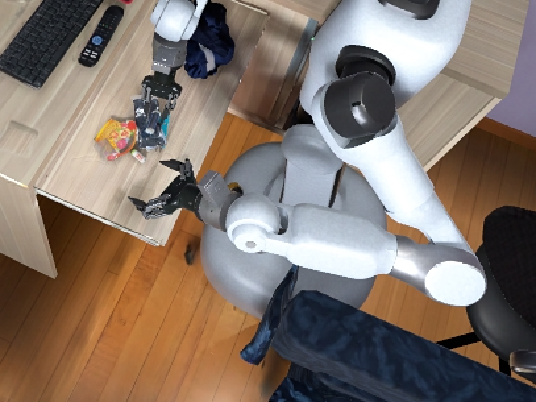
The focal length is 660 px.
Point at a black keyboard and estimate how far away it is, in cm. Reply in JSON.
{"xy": [45, 44], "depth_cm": 159.8}
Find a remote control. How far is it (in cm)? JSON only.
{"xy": [95, 41], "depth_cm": 162.0}
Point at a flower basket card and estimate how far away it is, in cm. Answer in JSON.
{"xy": [127, 128], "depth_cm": 161.4}
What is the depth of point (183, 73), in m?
1.727
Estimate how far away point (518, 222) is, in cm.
193.2
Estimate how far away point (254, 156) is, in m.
2.156
